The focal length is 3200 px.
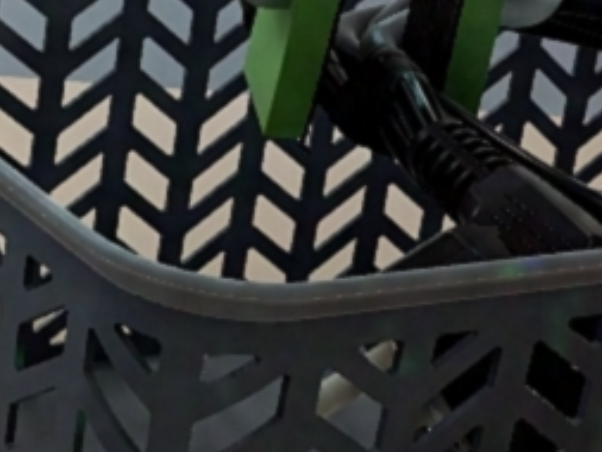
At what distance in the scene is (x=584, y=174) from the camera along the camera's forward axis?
73.4cm

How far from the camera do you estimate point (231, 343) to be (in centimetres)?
41.1

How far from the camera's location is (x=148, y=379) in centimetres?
41.5

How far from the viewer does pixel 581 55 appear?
72.0cm

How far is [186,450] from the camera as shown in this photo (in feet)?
1.372

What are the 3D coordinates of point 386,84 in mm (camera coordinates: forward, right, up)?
(537, 14, 24)

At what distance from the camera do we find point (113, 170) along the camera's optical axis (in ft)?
2.155

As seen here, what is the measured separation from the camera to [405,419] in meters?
0.434

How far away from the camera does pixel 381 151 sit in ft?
1.787

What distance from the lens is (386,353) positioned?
473 mm

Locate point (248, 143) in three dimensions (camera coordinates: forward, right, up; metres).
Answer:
(0.675, -0.011, 0.017)
